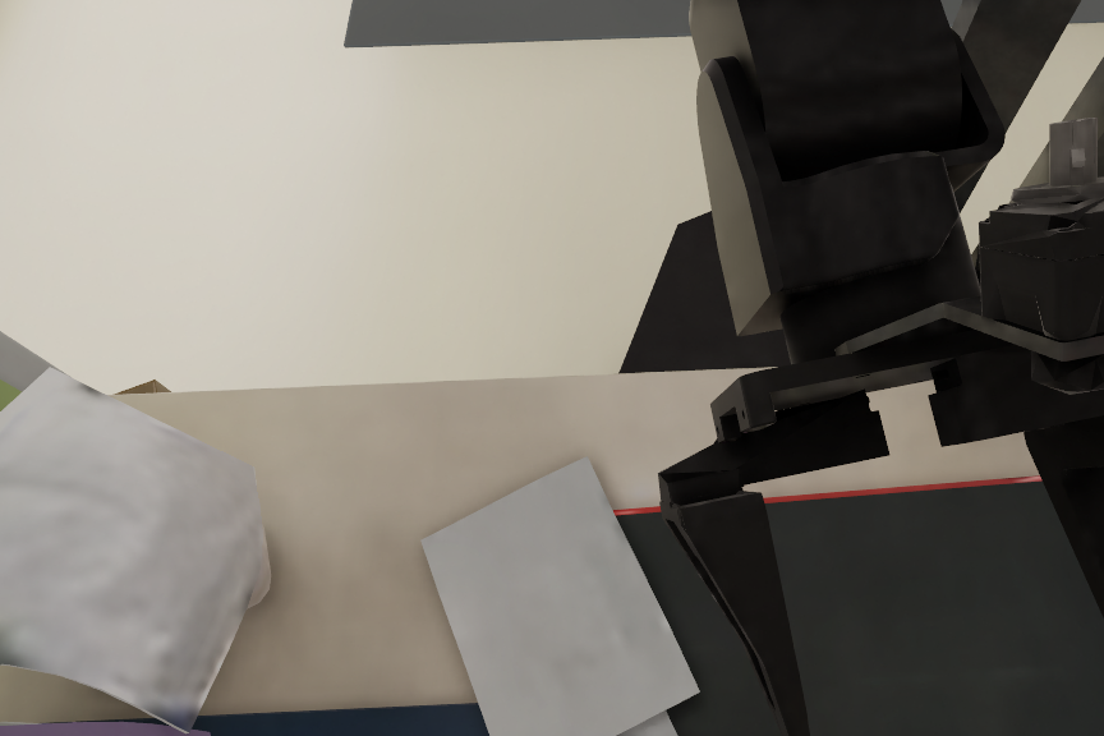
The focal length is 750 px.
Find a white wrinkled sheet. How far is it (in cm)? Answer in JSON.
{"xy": [84, 603], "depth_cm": 26.1}
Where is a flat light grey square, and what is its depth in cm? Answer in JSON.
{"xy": [576, 596], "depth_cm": 35.7}
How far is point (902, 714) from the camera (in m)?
0.337
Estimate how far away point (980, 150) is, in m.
0.204
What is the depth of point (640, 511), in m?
0.380
